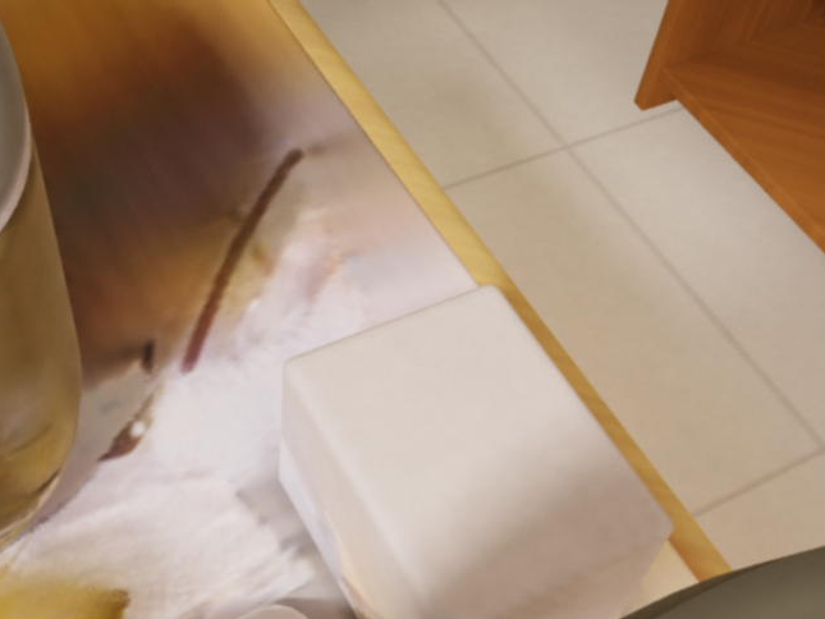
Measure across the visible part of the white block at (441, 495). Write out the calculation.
Actual span ≈ 12.7 cm
Edges: (326, 561), (590, 411)
Span in the image = √((590 − 326)² + (561 − 411)²) = 304 px
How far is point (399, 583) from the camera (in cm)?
41.6
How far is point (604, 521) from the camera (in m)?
0.423
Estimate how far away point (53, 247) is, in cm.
42.1
